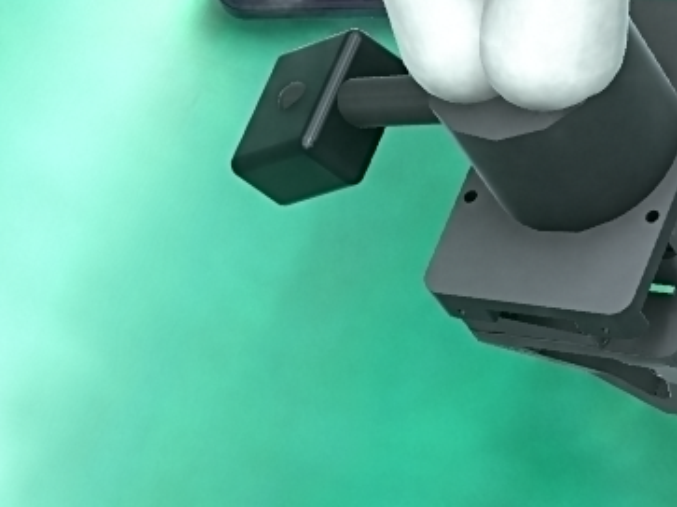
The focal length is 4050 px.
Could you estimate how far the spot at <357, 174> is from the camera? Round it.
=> Roughly 112 centimetres
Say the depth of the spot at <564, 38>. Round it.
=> Roughly 103 centimetres
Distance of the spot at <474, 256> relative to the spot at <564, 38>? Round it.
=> Roughly 9 centimetres
